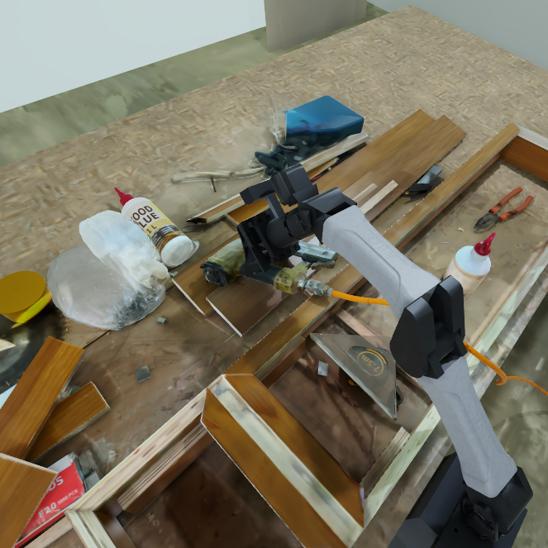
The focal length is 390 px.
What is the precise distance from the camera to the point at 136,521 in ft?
2.215

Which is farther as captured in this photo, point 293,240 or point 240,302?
point 240,302

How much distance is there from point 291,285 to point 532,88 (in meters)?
1.448

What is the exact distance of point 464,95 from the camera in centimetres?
136.1

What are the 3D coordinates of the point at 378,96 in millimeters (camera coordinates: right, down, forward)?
(381, -650, 1332)

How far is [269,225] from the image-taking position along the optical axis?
72.7cm

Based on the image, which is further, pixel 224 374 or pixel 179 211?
pixel 179 211

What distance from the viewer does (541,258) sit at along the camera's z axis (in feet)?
2.647

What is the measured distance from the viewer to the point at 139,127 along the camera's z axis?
1.189 m

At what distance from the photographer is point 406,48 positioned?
1538 millimetres

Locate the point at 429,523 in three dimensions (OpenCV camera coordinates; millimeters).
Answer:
(264, 414, 658)

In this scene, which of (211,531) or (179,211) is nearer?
(211,531)

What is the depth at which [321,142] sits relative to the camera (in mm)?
1125

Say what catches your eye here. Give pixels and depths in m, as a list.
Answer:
- brown cross divider (321,483): 0.576 m
- white plastic bag (124,257): 0.764 m
- wedge (1,346): 0.807 m
- olive green nail gun (316,257): 0.804 m

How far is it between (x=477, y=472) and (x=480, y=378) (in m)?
0.289

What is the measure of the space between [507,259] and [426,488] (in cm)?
58.4

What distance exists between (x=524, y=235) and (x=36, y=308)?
1.163 meters

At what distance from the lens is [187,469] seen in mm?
711
